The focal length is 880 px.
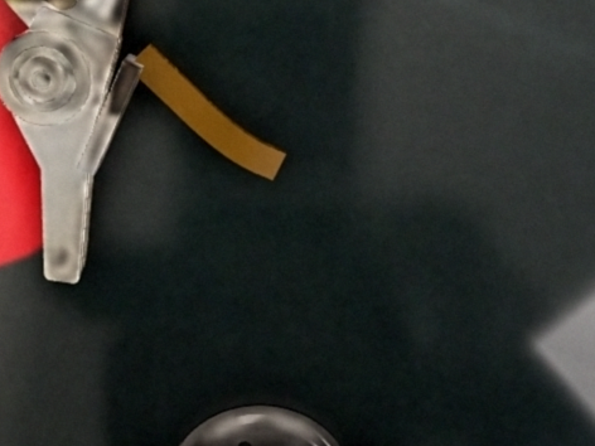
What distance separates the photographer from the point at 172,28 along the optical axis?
9.6cm

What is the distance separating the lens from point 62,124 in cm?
9.5

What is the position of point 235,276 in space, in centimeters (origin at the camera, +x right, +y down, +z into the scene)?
(-0.8, 0.6, 10.7)

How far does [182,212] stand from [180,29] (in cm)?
2.2

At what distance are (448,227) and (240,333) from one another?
2.9 cm

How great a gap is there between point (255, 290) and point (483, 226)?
2.8 centimetres

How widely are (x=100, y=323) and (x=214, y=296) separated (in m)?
0.015

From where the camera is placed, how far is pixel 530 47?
0.324 ft

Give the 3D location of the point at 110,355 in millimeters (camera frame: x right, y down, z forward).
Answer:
(-23, 16, 111)

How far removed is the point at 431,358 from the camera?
0.368ft

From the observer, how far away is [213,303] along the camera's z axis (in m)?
0.109

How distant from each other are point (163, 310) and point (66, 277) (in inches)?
0.53

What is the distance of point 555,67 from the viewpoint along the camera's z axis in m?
0.100

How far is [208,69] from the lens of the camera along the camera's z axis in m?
0.098

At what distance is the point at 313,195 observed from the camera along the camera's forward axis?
10.4cm

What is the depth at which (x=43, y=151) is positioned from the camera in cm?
9.6

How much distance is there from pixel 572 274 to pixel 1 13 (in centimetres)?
7.4

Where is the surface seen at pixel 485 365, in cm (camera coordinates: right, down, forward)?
(2.3, 1.8, 11.3)
